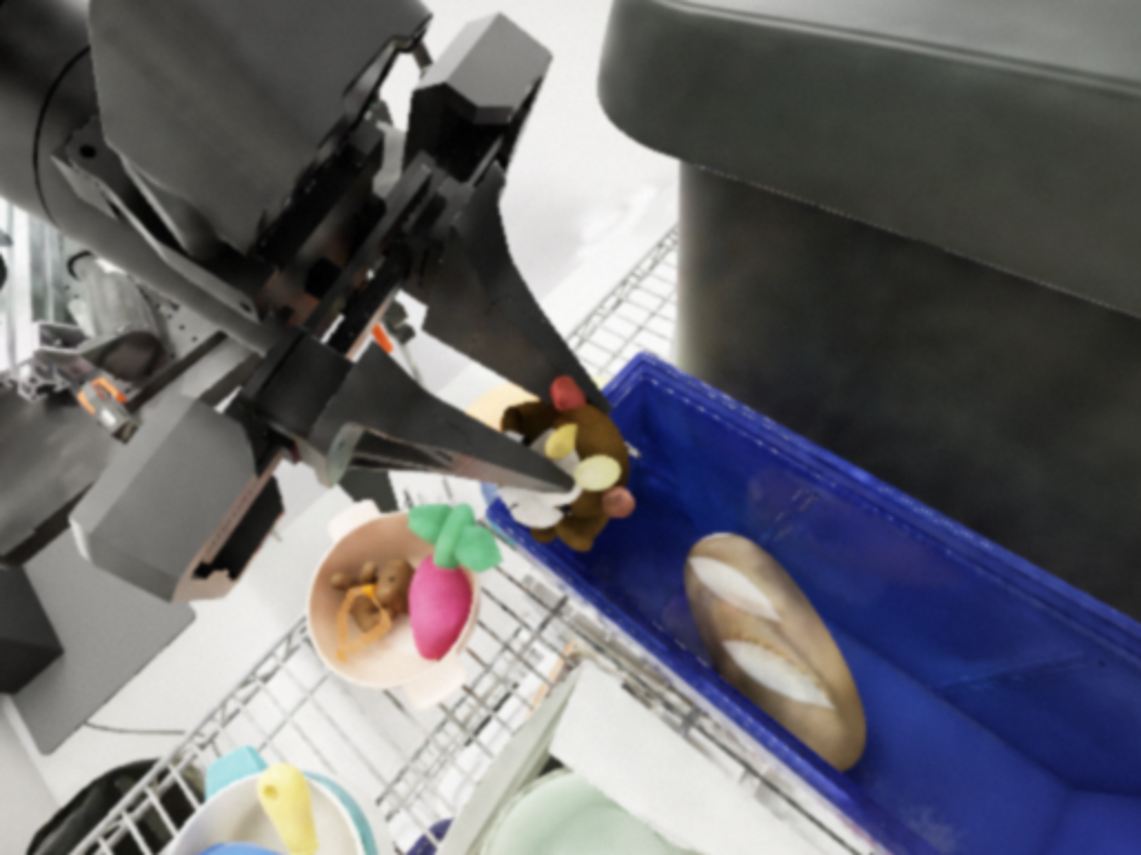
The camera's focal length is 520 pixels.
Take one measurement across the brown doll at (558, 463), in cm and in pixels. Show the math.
Real span ≈ 5.4 cm
Opposite edges: (510, 406), (607, 521)
Span in the image = √((607 - 510)² + (521 - 406)²) = 150 px
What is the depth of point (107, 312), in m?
0.470
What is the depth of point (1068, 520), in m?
0.233
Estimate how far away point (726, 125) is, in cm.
17.1
